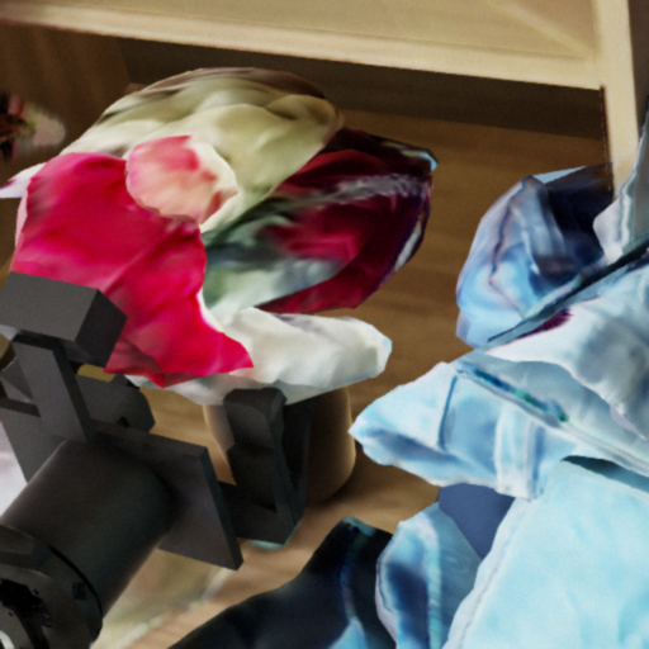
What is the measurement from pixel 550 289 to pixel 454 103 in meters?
0.37

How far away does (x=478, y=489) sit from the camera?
28.24 inches

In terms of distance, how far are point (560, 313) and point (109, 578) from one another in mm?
210

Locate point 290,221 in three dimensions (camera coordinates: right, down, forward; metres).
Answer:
(-0.014, -0.042, 0.744)

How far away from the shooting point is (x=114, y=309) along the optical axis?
68.5 cm

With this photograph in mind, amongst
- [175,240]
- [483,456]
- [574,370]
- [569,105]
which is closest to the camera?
[574,370]

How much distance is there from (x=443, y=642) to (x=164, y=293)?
17.1 centimetres

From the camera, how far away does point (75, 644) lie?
2.312ft

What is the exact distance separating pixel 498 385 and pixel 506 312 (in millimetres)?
36

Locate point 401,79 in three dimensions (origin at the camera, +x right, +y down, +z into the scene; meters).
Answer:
(0.043, -0.138, 1.026)

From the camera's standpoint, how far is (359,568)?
29.20 inches

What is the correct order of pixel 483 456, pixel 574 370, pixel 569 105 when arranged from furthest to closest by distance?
pixel 569 105 > pixel 483 456 > pixel 574 370

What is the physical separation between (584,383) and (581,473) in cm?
5.1

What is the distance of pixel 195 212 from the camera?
71.3 centimetres

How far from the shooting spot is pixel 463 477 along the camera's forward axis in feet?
2.13

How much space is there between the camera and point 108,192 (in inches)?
28.30

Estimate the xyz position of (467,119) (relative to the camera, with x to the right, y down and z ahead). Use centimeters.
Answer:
(8.1, -11.6, 102.9)

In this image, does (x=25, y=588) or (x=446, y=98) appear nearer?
(x=25, y=588)

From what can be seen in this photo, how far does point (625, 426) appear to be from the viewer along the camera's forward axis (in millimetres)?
625

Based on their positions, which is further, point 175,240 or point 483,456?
point 175,240

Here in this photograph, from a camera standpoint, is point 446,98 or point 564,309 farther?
point 446,98

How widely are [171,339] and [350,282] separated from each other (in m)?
0.08

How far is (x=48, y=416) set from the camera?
706 mm
